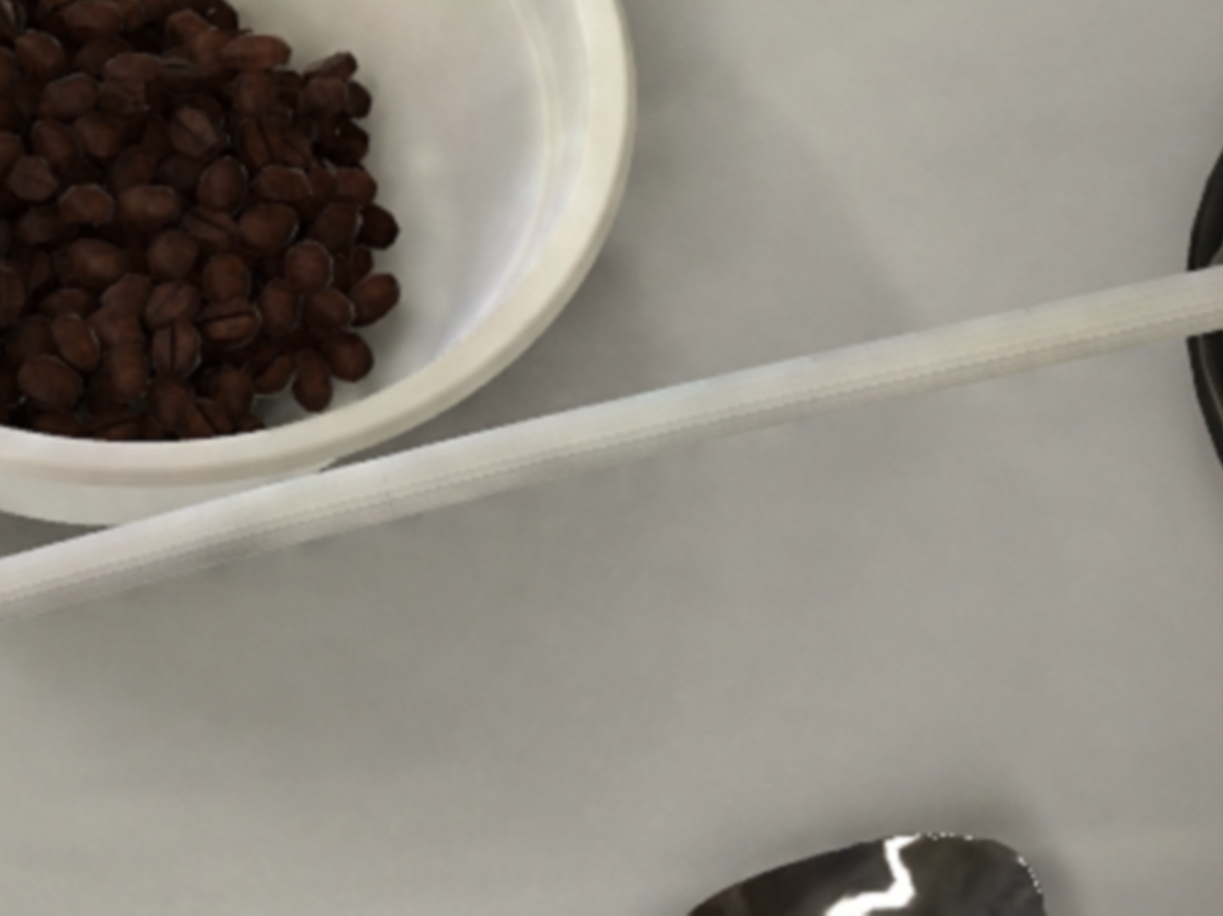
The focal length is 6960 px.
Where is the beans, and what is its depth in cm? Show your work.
Pixel: (281, 357)
Edge pixels: (206, 342), (350, 321)
Size in the image = √((350 - 206)² + (342 - 321)²) = 146 px
Physical size ≈ 2.3 cm
Depth = focal length · physical size / size in the image = 6960 · 2.3 / 146 = 109.6 cm
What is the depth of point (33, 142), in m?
1.064
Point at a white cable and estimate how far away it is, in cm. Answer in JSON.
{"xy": [991, 357], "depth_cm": 93.9}
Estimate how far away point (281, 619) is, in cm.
104.6
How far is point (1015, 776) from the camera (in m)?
1.042
